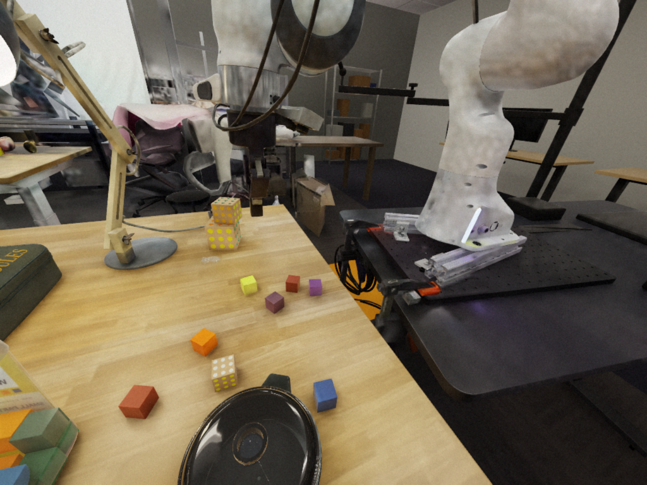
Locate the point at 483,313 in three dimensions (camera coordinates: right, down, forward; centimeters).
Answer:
(27.9, 12.4, 42.0)

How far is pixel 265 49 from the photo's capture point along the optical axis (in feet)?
0.85

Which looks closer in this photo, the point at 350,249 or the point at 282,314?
the point at 282,314

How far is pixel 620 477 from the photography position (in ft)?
2.78

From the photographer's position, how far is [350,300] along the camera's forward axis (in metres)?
0.49

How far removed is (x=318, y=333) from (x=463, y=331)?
0.770 ft

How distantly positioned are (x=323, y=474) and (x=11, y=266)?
0.60 meters

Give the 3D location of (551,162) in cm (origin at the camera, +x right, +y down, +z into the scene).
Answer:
(78.8, -27.6, 82.8)

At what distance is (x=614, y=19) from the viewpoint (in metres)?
0.29

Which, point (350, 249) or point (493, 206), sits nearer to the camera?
point (493, 206)

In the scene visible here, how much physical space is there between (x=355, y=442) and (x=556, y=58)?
0.55 meters

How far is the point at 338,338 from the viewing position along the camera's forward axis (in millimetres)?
409

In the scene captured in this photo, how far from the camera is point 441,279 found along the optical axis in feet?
1.47

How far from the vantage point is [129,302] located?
0.46m

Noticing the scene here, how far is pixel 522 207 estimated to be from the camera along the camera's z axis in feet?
2.69

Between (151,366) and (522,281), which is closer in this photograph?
(151,366)

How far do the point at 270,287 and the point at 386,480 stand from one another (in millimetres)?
353
